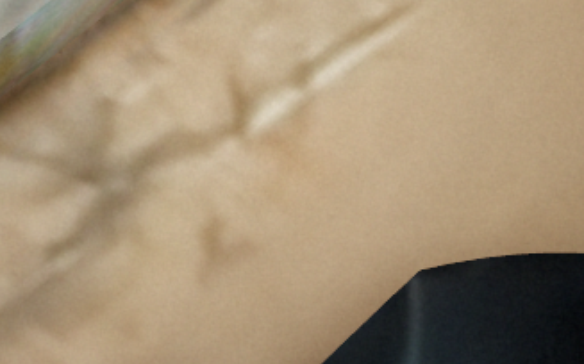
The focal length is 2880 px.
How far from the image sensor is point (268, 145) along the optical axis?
42.1cm

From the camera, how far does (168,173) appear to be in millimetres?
419

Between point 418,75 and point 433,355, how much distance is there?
65mm

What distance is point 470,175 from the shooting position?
41.8 centimetres

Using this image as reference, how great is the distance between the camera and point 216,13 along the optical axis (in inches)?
17.06

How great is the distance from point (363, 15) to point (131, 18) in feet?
0.12

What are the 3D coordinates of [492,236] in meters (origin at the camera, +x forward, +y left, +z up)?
(0.412, -0.029, -0.008)

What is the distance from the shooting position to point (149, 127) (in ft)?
1.39

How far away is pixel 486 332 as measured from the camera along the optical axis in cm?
37.2

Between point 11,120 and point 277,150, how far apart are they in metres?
0.04

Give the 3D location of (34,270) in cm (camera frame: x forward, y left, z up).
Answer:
(41.0, 3.7, -1.3)

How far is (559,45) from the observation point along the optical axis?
42.9cm

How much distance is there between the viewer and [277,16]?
433 mm

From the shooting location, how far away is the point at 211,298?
1.337 ft

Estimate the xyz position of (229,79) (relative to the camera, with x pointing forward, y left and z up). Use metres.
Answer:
(0.427, 0.009, 0.015)

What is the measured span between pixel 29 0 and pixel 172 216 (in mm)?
38

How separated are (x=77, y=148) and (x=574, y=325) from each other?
89 millimetres
